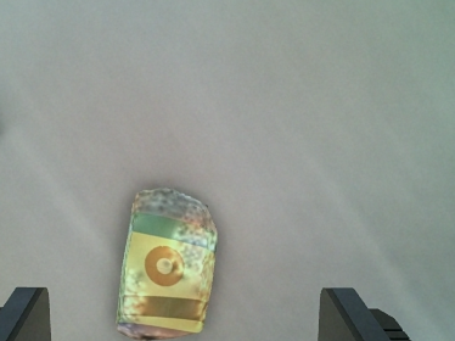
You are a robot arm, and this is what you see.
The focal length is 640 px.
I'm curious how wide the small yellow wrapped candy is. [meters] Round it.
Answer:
0.04 m
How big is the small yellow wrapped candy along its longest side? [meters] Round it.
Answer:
0.06 m
